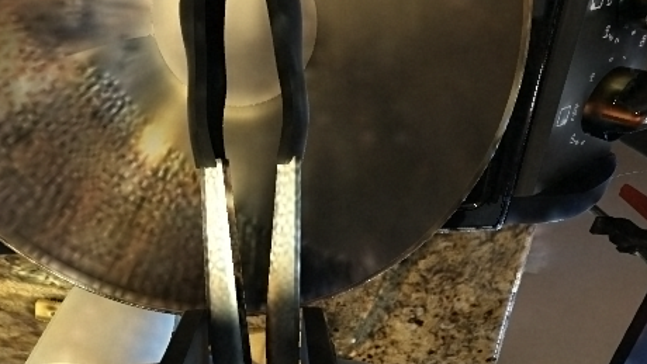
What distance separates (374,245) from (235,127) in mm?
122

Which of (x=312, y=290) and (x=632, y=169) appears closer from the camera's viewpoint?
(x=312, y=290)

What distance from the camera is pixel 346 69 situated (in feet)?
0.744

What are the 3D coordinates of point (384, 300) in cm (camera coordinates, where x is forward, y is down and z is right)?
(39.9, 11.4, 5.7)

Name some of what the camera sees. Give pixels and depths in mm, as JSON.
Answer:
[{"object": "stove knob", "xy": [605, 115], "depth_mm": 293}]

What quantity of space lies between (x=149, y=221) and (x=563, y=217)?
1.017 ft

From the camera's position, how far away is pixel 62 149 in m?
0.177

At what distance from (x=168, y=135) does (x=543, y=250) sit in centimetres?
161.9

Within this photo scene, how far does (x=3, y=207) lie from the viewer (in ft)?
0.466

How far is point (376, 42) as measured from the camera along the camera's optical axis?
0.678 ft

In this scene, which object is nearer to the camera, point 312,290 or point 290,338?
point 290,338

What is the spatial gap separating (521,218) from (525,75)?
0.398 feet

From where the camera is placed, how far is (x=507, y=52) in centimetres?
12.8

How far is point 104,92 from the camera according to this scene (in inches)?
8.00

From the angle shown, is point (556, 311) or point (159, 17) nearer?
point (159, 17)

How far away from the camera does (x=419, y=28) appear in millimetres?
179

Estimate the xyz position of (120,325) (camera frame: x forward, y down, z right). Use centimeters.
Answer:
(26.5, 10.0, -14.1)

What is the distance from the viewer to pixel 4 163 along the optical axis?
14.8 centimetres
